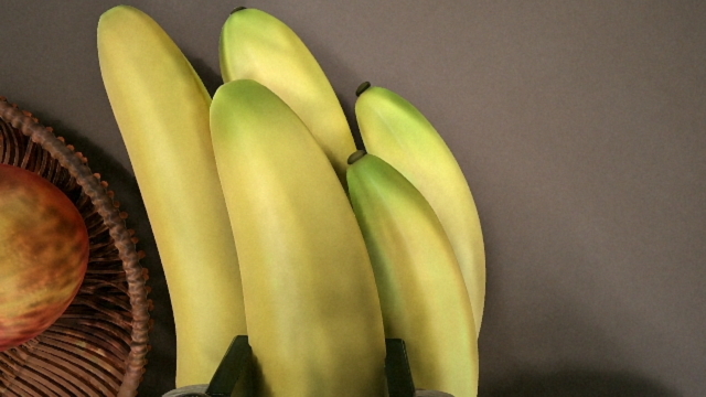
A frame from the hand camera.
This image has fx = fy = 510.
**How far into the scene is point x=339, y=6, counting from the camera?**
23.1 cm

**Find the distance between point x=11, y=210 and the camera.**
17.9 cm

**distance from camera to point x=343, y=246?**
13.8 cm

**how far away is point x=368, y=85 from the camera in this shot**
18.5 cm

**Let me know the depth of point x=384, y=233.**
15.6 cm

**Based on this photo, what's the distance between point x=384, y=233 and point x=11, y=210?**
13.3 cm

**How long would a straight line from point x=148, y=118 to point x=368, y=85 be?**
7.7 cm

